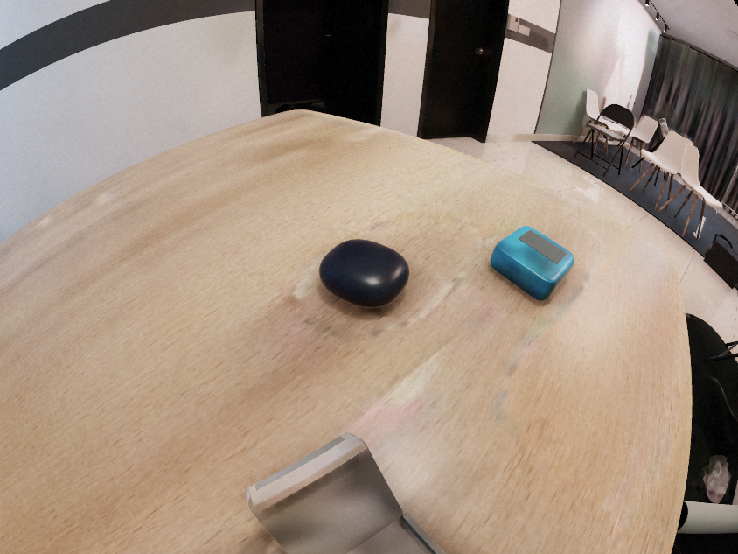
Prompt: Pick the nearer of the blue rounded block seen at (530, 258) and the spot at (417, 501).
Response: The spot at (417, 501).

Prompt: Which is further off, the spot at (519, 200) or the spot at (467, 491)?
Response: The spot at (519, 200).

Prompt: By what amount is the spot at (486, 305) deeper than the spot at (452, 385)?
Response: 4.6 cm.

